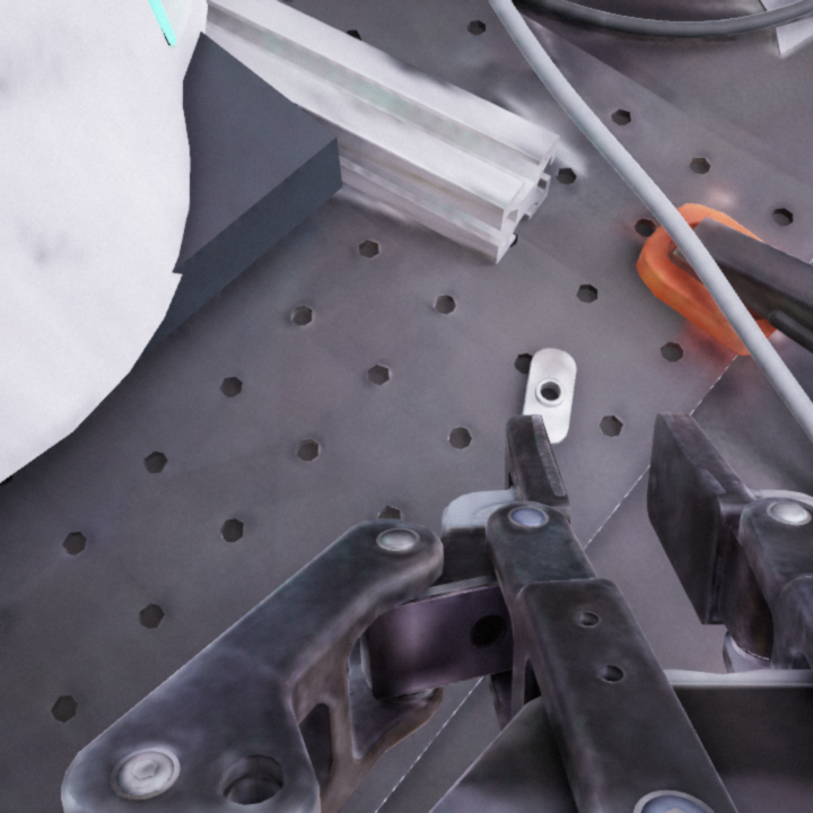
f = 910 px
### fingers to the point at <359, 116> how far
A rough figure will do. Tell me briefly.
11 cm in a straight line.

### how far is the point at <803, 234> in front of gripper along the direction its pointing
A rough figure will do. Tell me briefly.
8 cm forward.

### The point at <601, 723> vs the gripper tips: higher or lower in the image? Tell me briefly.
The point at <601, 723> is lower in the image.

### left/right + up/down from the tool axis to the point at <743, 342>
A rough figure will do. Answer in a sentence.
Go 4 cm right and 1 cm up.

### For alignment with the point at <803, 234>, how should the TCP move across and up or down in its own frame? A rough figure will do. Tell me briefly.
Just 6 cm right and 3 cm up.

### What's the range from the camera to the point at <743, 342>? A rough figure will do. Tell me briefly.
Maybe 21 cm.

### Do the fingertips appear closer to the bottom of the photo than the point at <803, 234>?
Yes.

